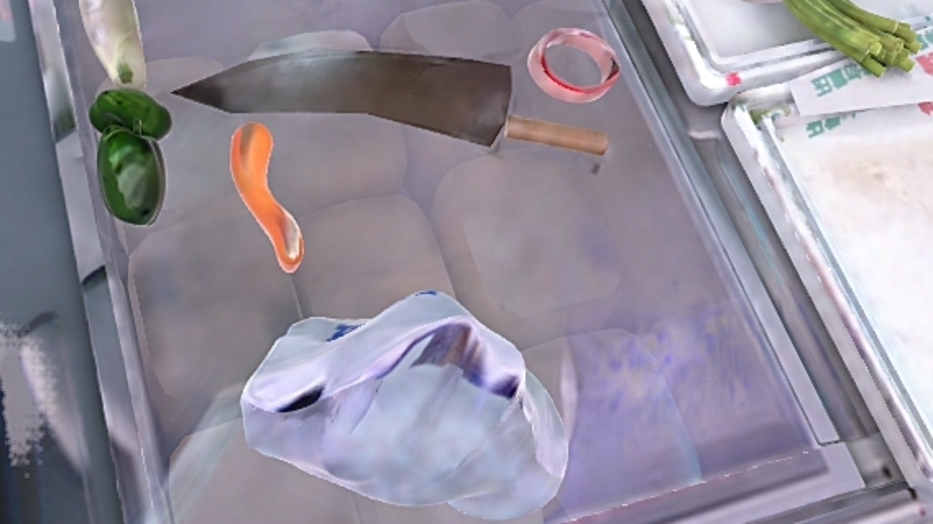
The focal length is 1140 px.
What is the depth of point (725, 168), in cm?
132.9
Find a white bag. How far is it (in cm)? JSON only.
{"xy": [404, 427], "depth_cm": 93.6}
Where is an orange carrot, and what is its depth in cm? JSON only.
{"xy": [247, 143], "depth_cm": 120.9}
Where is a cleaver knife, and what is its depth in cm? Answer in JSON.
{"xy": [472, 87], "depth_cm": 133.4}
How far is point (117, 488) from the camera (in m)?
1.067
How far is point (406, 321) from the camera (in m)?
1.009
